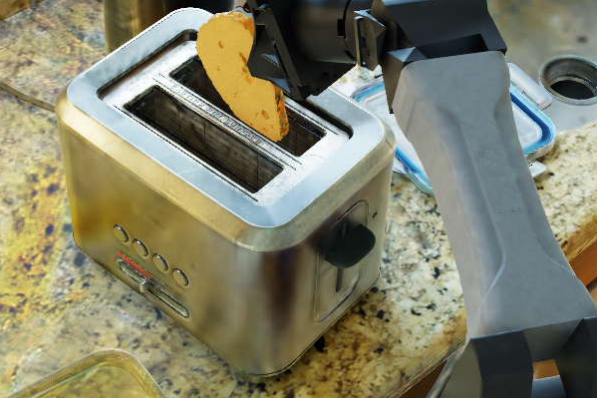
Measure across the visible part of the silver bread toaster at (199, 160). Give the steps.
True size ~ 31.6 cm
Endpoints: (82, 72), (369, 289)
Size in pixels = sqrt((369 - 82)**2 + (289 - 72)**2) = 360 px
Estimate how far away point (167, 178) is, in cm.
98.5
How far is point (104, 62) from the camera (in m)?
1.069
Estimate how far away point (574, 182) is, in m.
1.265
